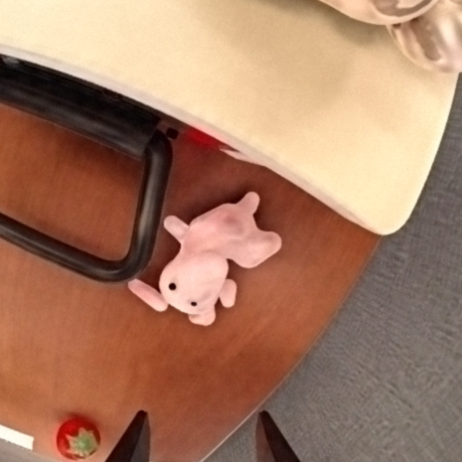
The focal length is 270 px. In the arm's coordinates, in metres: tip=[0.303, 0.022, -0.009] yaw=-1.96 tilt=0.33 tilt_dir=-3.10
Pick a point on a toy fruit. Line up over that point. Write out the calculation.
Toy fruit: at (82, 441)
Spot straight below the gripper: (185, 312)
Offset right in the image ~ -0.095 m
Offset up in the image ~ -0.136 m
Image right, in the arm's axes = (cos(yaw), sin(yaw)) = (cos(-1.96), sin(-1.96)) = (-0.379, -0.925)
Image up, in the arm's axes = (-sin(yaw), cos(yaw)) = (0.925, -0.379)
Move = offset right * image right + offset up * image up = -0.095 * (-0.379, -0.925) + (-0.136) * (0.925, -0.379) = (-0.090, 0.139) m
New position = tip + move = (0.303, 0.022) + (-0.090, 0.139) = (0.213, 0.161) m
Distance to move = sqrt((-0.090)**2 + 0.139**2) = 0.166 m
Already lined up (within 0.02 m)? 0.166 >= 0.02, so no
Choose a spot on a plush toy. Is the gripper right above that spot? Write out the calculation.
Plush toy: at (188, 285)
Spot straight below the gripper: (185, 312)
Offset right in the image ~ 0.002 m
Offset up in the image ~ 0.022 m
Image right, in the arm's axes = (cos(yaw), sin(yaw)) = (cos(-1.96), sin(-1.96)) = (-0.379, -0.925)
Image up, in the arm's axes = (-sin(yaw), cos(yaw)) = (0.925, -0.379)
Move = offset right * image right + offset up * image up = 0.002 * (-0.379, -0.925) + 0.022 * (0.925, -0.379) = (0.020, -0.010) m
New position = tip + move = (0.303, 0.022) + (0.020, -0.010) = (0.323, 0.012) m
Distance to move = sqrt(0.020**2 + (-0.010)**2) = 0.022 m
Lined up (within 0.02 m)? 0.022 >= 0.02, so no
